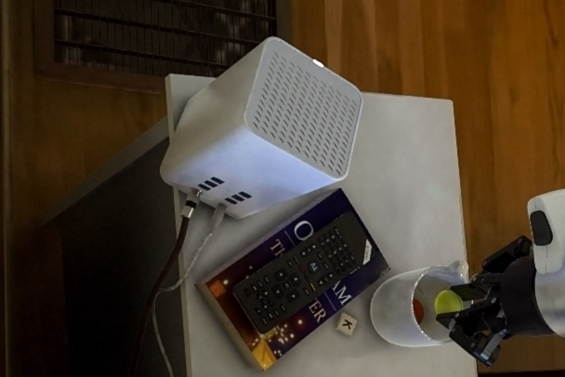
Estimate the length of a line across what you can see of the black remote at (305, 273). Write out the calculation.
Real span ~ 5.5 cm
Edges: (289, 249), (320, 294)
Span in pixels = sqrt((320 - 289)**2 + (294 - 249)**2) = 55 px
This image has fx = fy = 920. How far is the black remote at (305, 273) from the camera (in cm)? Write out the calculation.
Depth = focal length * real span / span in pixels = 920 * 5.5 / 55 = 92.0 cm
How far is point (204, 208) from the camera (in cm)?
93.1
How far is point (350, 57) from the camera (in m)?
1.78
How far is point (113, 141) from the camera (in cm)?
151.3
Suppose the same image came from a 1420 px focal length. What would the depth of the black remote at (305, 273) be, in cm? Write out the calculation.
Depth = focal length * real span / span in pixels = 1420 * 5.5 / 55 = 142.0 cm
